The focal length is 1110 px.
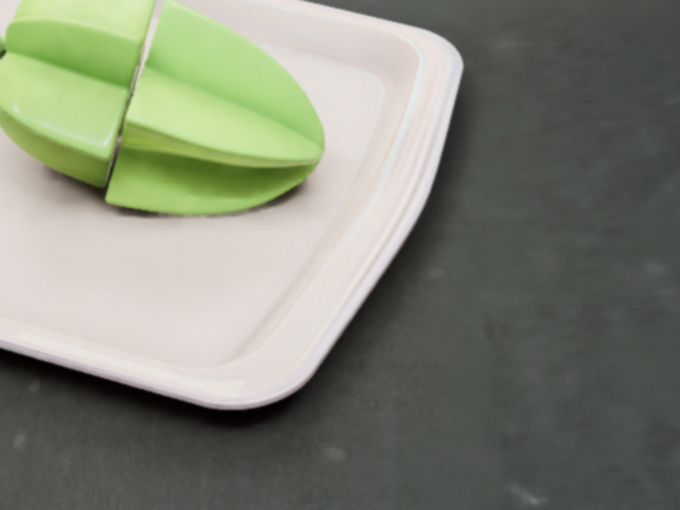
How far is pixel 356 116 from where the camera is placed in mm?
297

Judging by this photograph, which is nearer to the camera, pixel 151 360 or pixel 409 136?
pixel 151 360

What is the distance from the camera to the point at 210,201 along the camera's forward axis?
0.26 metres

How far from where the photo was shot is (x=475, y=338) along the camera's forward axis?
0.24 metres

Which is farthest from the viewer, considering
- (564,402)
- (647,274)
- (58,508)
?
(647,274)

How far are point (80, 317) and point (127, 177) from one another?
36 mm

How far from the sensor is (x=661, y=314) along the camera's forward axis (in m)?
0.25

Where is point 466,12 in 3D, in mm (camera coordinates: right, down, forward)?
(40, -76, 346)

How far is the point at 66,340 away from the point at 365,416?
0.06 meters

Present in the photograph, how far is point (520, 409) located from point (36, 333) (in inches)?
3.89

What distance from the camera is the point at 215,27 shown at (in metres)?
0.25

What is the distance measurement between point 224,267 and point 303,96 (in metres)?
0.04

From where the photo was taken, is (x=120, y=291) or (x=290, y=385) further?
(x=120, y=291)

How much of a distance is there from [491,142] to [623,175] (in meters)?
0.04

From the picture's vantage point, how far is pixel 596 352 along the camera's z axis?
0.787 feet

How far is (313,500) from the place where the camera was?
208 mm

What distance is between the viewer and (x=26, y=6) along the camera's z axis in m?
0.25

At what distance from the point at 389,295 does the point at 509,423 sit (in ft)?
0.14

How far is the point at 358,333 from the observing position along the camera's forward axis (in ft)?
0.79

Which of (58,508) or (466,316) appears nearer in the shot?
(58,508)

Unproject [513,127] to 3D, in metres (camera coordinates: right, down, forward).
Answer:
(0.047, -0.035, 0.301)

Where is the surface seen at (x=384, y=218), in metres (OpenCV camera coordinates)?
(0.010, -0.008, 0.252)

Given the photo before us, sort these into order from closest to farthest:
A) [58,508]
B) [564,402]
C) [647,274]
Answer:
[58,508] < [564,402] < [647,274]
